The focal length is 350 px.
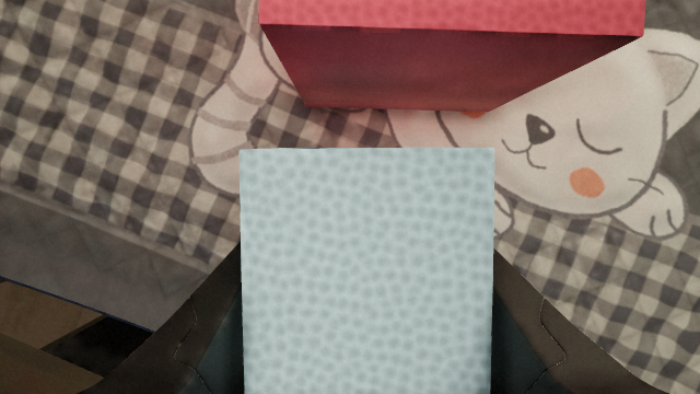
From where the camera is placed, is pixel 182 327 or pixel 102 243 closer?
pixel 182 327

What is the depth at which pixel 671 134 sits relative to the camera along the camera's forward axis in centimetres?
19.2

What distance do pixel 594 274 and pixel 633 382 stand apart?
0.16 metres

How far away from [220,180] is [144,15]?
0.321ft

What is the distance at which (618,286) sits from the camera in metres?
0.20

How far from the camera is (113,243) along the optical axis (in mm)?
194

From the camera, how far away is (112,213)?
0.20 metres

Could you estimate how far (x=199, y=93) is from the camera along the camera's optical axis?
190mm

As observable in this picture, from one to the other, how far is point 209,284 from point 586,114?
206 millimetres

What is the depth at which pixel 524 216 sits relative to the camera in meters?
0.19

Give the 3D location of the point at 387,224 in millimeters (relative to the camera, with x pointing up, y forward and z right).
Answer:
(-6, 80, 9)

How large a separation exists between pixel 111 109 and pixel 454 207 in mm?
197

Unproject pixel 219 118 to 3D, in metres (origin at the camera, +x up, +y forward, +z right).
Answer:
(0.043, 0.191, -0.072)

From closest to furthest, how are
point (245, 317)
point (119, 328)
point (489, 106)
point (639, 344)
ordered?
point (245, 317) → point (489, 106) → point (639, 344) → point (119, 328)

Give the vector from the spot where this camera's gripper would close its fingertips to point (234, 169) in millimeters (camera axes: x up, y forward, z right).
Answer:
(27, 77, -66)

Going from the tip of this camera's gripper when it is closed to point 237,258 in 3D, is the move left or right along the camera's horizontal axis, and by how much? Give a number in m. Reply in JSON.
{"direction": "left", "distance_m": 0.032}

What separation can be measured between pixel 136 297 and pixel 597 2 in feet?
0.78

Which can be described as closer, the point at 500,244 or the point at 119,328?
the point at 500,244

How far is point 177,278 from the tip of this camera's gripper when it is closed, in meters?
0.13

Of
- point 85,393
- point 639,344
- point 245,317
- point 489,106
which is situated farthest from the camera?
point 639,344

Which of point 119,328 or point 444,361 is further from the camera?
point 119,328

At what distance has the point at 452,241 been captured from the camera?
81 mm

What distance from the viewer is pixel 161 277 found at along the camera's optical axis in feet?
0.64

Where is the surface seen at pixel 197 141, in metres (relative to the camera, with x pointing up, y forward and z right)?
(0.031, 0.192, -0.084)

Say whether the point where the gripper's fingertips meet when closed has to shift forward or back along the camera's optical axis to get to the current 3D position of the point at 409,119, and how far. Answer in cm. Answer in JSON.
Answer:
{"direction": "forward", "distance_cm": 7.7}

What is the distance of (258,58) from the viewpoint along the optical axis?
0.623 ft

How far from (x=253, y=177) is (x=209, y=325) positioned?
0.03m
